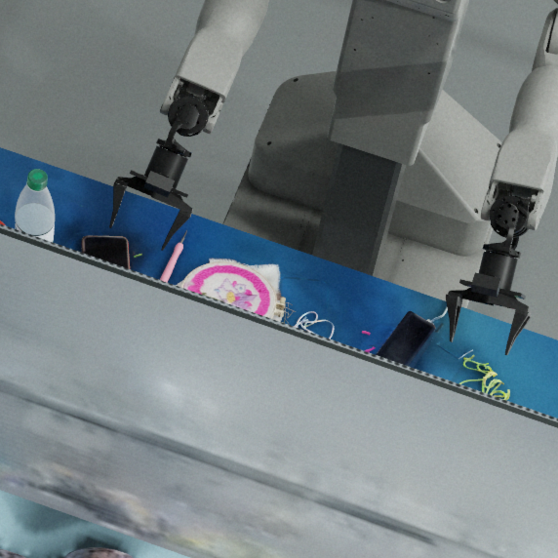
What is the direct line distance between the black power bank at pixel (417, 329) and the spot at (251, 39)?
A: 1.9 ft
B: 3.5 ft
Answer:
A
Compare the depth of the spot at (458, 273) and the spot at (514, 109); which is closer to the camera?
A: the spot at (458, 273)
B: the spot at (514, 109)
Answer:
B
What depth does the camera see the black power bank at pixel (417, 329) at?
A: 25.6 ft
B: 8.4 ft
C: 14.6 ft
Answer:
C
How far off is the spot at (538, 89) from whoever took this picture?
A: 25.8 ft
B: 14.8 ft
Answer:
B
